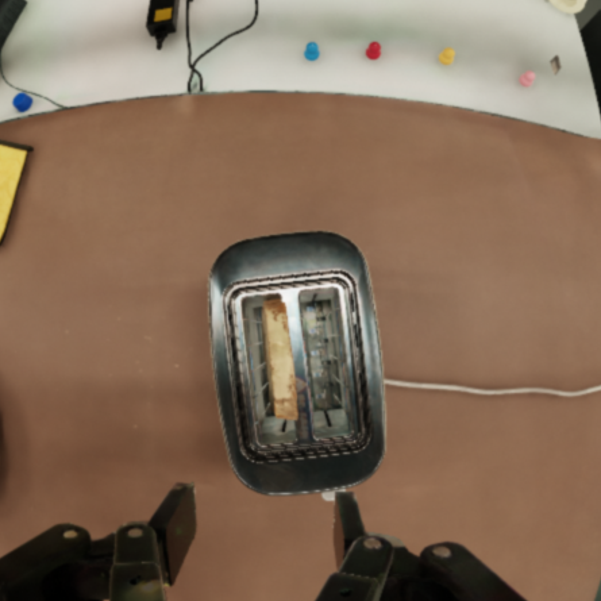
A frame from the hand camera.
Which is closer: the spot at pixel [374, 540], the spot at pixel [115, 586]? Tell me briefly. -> Closer: the spot at pixel [115, 586]
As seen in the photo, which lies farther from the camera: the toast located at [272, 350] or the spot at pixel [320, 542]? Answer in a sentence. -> The spot at pixel [320, 542] is the farther one.
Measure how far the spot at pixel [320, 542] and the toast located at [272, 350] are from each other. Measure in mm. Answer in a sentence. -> They're about 365 mm apart.
